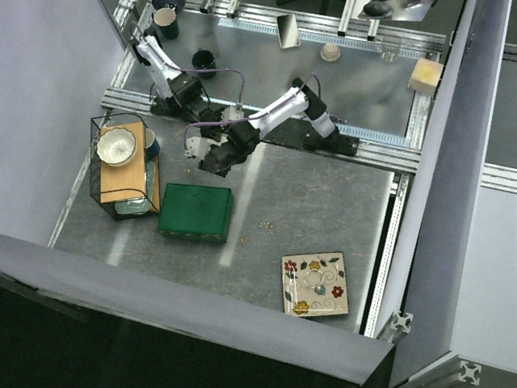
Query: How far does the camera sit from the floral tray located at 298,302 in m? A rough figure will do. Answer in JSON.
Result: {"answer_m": 1.9}
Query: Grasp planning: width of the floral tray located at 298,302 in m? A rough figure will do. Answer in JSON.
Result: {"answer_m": 0.2}
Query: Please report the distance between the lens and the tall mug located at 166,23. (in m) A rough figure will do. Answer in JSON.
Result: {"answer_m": 2.3}
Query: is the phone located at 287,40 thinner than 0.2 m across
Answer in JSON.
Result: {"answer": true}
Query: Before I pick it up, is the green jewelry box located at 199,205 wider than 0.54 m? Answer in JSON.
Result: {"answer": false}
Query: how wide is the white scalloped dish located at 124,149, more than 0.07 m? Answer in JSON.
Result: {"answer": true}
